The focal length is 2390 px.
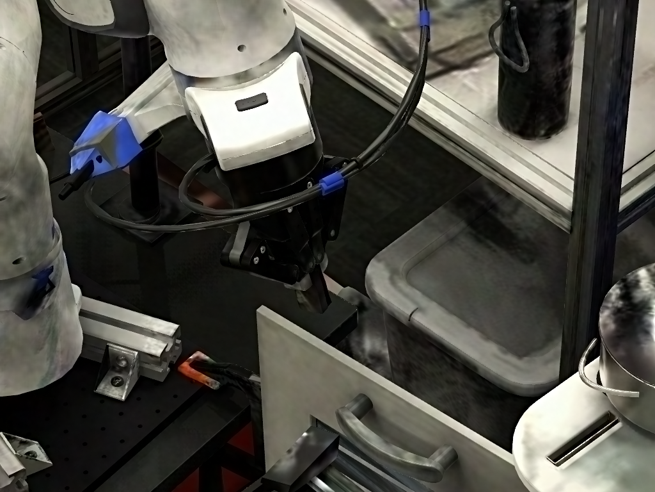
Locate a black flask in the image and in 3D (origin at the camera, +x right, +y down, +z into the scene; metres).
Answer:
[546,87], at (0.242, -0.175, 2.647)

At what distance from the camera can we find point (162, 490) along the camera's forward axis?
2.295 m

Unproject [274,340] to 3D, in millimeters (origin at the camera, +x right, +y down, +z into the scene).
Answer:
(-39, 70, 1771)

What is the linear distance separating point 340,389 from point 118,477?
595mm

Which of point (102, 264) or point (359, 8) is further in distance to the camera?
point (359, 8)

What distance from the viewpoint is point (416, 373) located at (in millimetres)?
3139

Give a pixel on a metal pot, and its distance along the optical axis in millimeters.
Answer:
(625,389), 1519 millimeters

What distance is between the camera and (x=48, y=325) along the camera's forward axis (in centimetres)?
225.3

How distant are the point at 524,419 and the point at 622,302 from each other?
0.098m

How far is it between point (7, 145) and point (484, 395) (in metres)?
1.173

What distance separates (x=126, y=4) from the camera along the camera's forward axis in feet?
5.038

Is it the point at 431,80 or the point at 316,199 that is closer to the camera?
the point at 316,199

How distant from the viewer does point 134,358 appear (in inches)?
92.10

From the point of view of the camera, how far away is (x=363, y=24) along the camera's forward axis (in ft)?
9.361

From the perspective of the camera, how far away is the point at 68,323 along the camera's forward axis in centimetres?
228.6

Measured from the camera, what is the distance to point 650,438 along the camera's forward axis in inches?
60.39

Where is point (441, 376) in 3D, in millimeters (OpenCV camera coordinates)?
(147, 168, 3093)

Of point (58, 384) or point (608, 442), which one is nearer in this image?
point (608, 442)

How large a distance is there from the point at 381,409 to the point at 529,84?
0.982 meters
